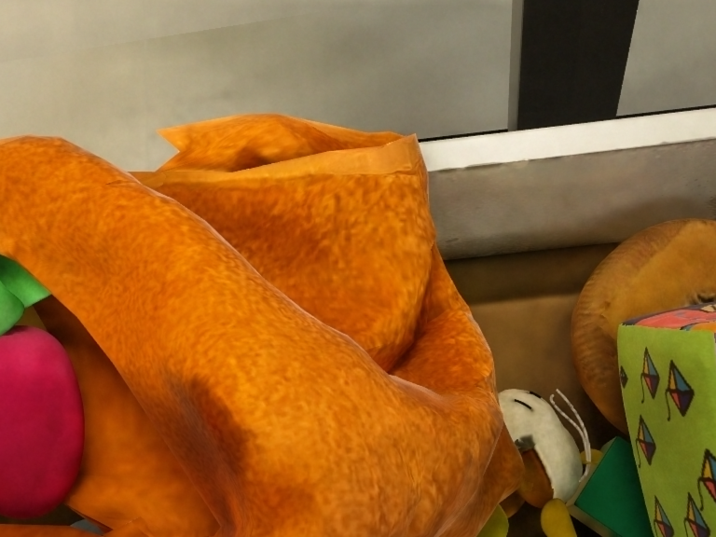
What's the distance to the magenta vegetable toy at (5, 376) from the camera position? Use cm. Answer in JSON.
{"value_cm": 34.0}
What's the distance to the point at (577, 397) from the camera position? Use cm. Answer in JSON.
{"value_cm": 41.3}
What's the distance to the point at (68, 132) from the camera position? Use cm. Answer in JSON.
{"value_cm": 107.0}
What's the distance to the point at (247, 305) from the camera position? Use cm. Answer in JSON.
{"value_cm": 29.0}
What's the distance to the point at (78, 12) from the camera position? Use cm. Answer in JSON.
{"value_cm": 113.4}
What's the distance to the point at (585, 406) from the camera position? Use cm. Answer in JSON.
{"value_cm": 41.3}
